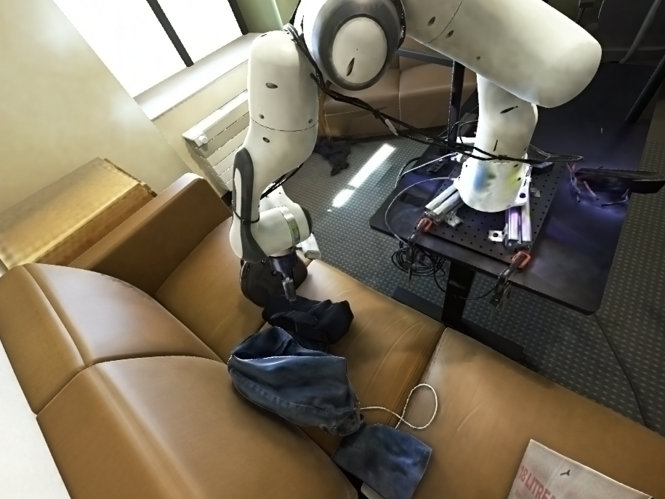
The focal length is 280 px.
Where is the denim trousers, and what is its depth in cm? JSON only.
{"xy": [310, 380], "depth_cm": 71.8}
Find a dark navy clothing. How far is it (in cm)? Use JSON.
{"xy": [301, 316], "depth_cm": 85.4}
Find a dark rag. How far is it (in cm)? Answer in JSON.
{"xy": [338, 158], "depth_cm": 226.1}
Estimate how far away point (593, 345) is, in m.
1.211
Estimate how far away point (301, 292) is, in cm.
108.5
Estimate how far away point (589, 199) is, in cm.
77.1
